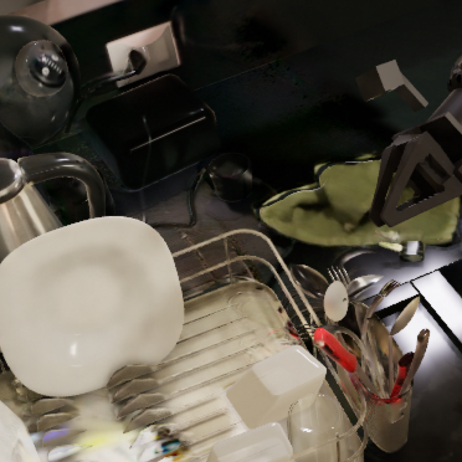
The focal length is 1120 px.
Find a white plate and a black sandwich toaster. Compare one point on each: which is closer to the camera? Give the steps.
White plate: pixel (55, 328), depth ~ 136.5 cm
Black sandwich toaster: pixel (134, 134), depth ~ 166.2 cm
Depths: 136.5 < 166.2
Answer: white plate
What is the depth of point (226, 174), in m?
1.683
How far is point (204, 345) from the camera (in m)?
1.422
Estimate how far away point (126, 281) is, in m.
1.366
